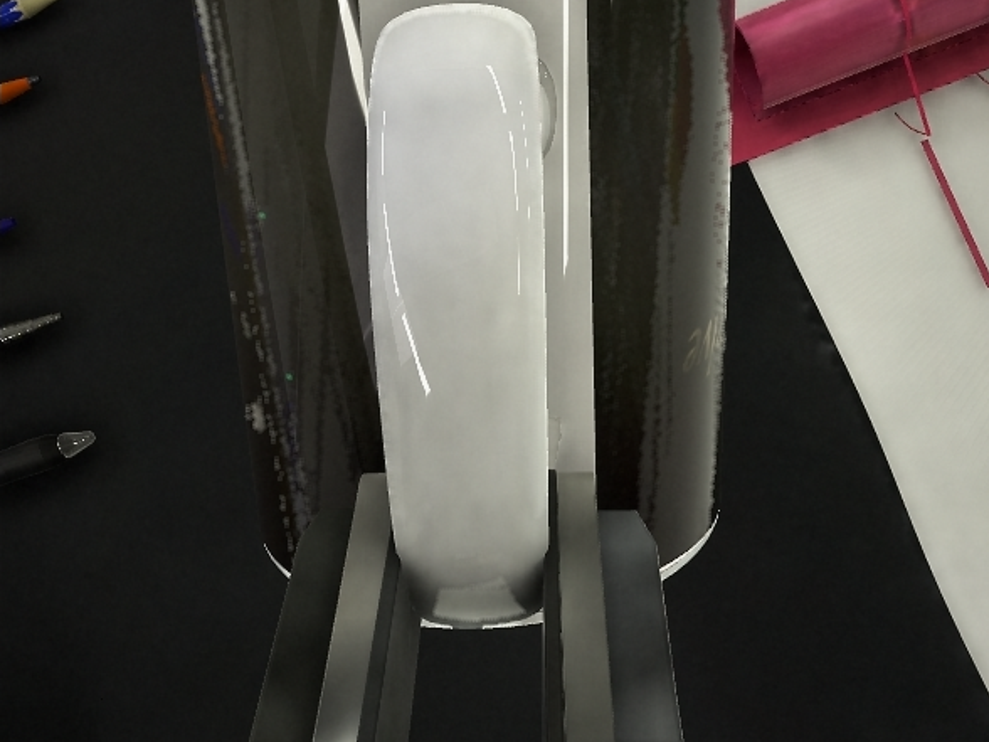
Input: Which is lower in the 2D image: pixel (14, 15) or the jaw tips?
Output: the jaw tips
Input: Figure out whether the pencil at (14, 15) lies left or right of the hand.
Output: left
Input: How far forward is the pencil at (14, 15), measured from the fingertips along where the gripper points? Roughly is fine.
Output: approximately 25 cm
